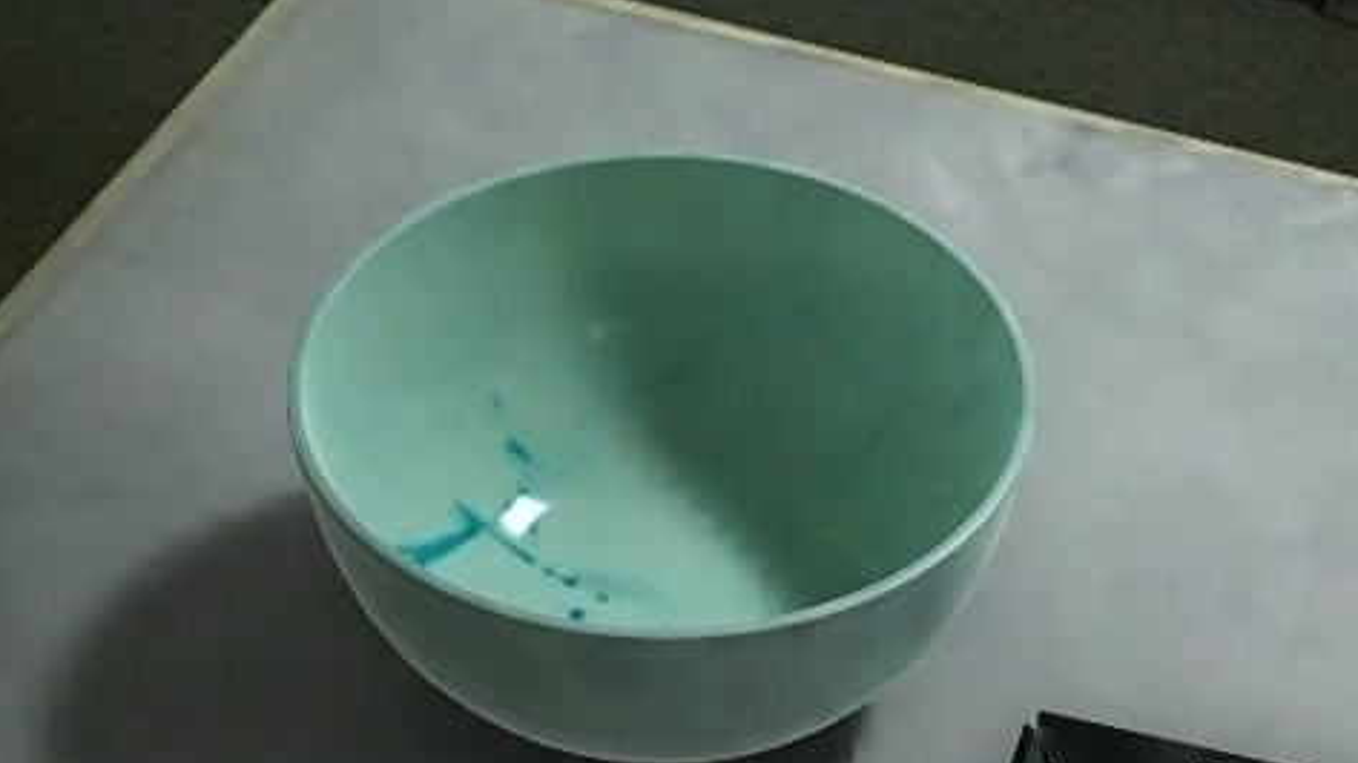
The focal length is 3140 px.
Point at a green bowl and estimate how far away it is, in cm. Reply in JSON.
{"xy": [604, 489], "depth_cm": 70.3}
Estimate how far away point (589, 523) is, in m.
0.70
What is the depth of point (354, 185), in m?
0.80
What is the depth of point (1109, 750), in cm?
64.8
